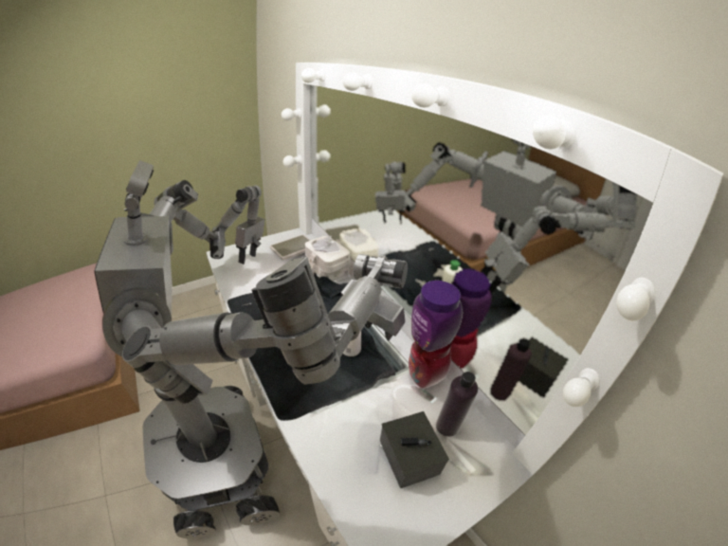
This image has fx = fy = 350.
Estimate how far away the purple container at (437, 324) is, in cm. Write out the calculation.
Real size ~ 12.9 cm
Endpoints: (411, 319), (458, 329)
Apparent size = sqrt((458 - 411)**2 + (329 - 319)**2) = 48 px
Distance = focal length * real size / apparent size = 350 * 12.9 / 48 = 94.1 cm
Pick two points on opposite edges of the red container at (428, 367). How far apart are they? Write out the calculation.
Real size ~ 12.3 cm
Endpoints: (408, 362), (448, 372)
Apparent size = sqrt((448 - 408)**2 + (372 - 362)**2) = 41 px
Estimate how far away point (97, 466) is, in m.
1.304
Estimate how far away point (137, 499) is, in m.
1.229
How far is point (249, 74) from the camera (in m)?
1.988
